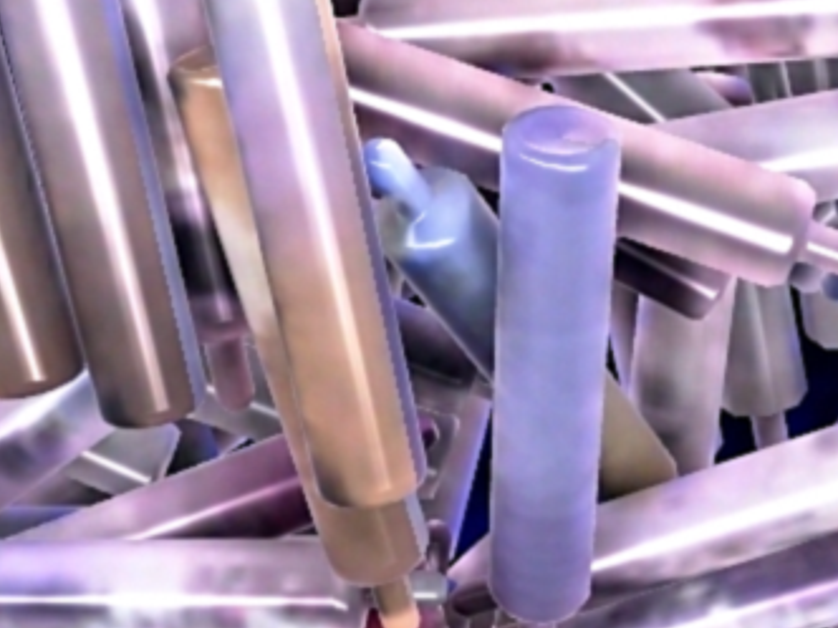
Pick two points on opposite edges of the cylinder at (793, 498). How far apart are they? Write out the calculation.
True size ≈ 1.1 cm
Edges: (775, 443), (807, 540)
Size in the image = √((807 - 775)² + (540 - 443)²) = 102 px
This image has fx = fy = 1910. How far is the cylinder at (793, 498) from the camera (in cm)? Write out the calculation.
Distance from the camera = focal length · true size / size in the image = 1910 · 1.1 / 102 = 20.6 cm
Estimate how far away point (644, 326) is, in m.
0.219
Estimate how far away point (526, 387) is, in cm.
18.0
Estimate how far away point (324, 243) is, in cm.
16.8
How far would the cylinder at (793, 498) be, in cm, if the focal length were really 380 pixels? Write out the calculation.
Distance from the camera = focal length · true size / size in the image = 380 · 1.1 / 102 = 4.1 cm
